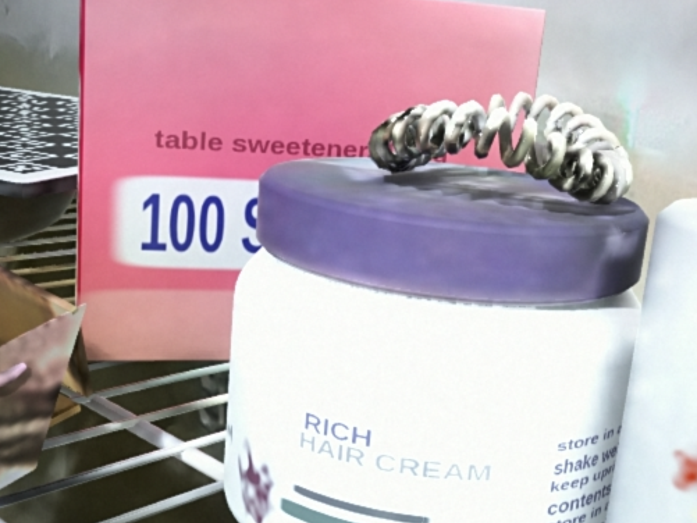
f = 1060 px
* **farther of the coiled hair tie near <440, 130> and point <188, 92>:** point <188, 92>
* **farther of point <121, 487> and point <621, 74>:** point <121, 487>
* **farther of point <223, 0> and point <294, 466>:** point <223, 0>
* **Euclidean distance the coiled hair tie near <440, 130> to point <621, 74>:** 28.7 centimetres
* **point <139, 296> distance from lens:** 37.0 centimetres
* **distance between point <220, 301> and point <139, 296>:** 2.8 centimetres
